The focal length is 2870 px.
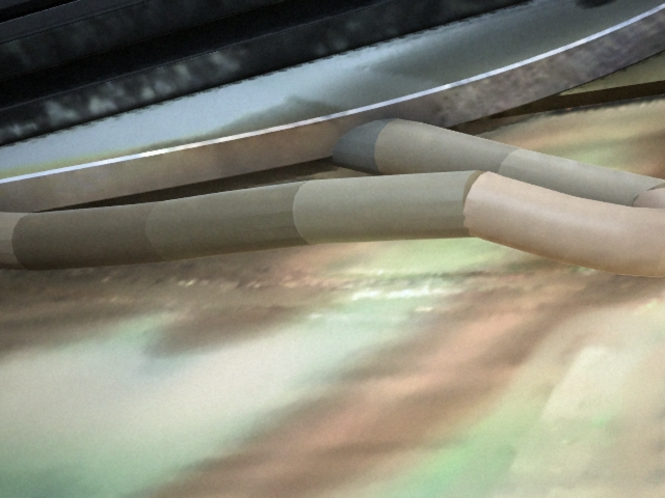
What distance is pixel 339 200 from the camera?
1.738 feet

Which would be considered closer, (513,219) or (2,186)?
(513,219)

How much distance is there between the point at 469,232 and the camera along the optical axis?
0.514 m

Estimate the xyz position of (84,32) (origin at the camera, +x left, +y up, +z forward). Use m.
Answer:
(0.052, 0.045, 0.602)

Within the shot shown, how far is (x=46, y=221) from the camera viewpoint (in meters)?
0.585

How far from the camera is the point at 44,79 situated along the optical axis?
62.1 centimetres

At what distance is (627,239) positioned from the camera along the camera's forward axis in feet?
1.624

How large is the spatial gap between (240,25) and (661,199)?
0.134 meters

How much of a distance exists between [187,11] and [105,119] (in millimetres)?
35

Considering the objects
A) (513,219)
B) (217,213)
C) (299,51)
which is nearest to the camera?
(513,219)

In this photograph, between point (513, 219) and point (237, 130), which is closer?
point (513, 219)

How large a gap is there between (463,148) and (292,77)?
0.061 metres

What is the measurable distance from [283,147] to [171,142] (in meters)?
0.026

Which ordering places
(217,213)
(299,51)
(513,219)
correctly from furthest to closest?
(299,51)
(217,213)
(513,219)

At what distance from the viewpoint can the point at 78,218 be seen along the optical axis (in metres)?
0.579

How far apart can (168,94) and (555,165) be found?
0.368 ft

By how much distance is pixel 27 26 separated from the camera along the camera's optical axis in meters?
0.608

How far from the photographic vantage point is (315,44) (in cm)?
59.4

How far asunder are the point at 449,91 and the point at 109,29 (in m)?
0.079

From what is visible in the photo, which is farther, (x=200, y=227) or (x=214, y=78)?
(x=214, y=78)

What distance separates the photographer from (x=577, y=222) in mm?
500

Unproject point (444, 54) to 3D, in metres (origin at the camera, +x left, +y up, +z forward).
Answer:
(-0.022, 0.039, 0.576)

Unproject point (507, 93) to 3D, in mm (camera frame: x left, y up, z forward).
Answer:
(-34, 31, 565)
